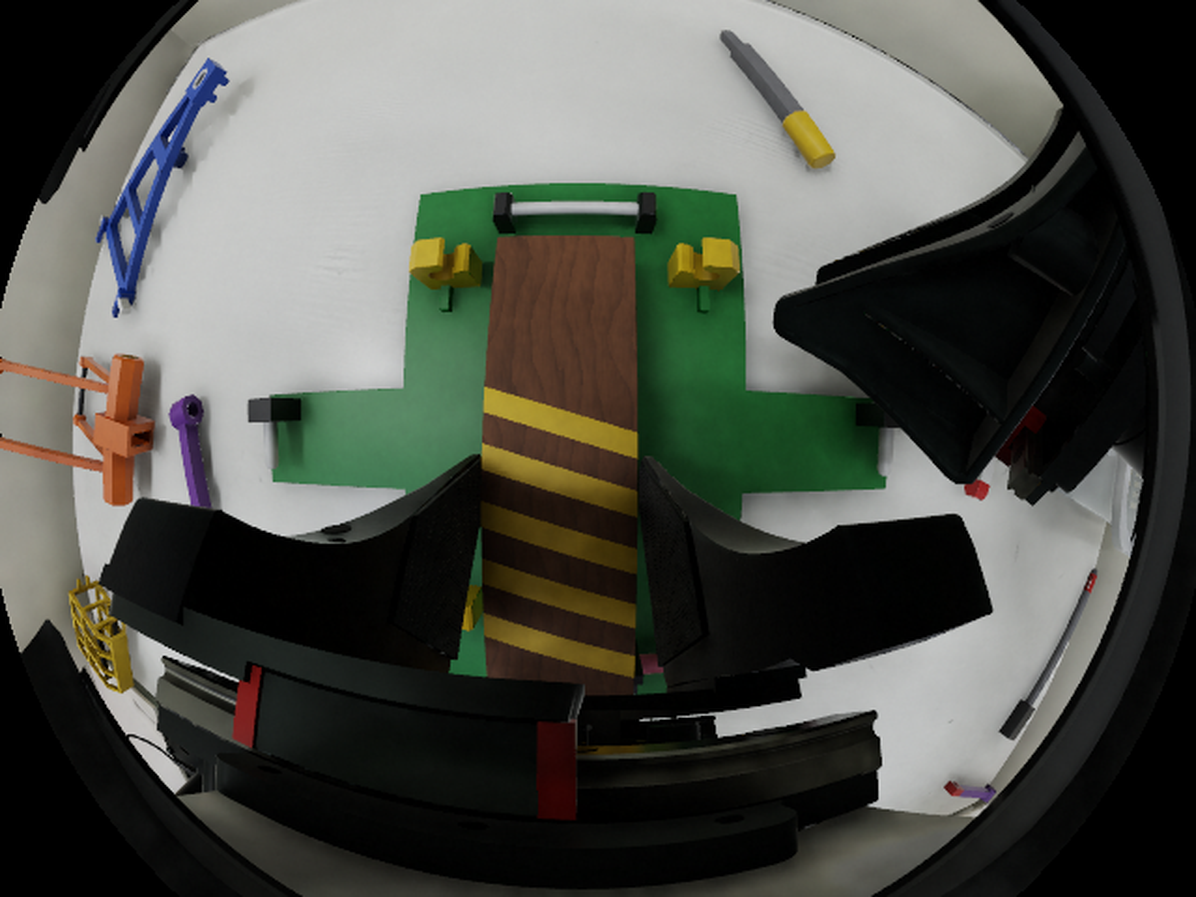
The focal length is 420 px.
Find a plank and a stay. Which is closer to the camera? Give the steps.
Plank: at (552, 389), depth ≈ 14.5 cm
Stay: at (182, 415), depth ≈ 16.9 cm
Depths: 14.5 < 16.9
Answer: plank
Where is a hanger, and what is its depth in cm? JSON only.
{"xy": [120, 447], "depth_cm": 15.4}
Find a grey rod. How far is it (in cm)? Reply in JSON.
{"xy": [780, 94], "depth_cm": 16.6}
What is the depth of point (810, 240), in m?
0.189
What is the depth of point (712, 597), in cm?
7.3
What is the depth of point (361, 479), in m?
0.186
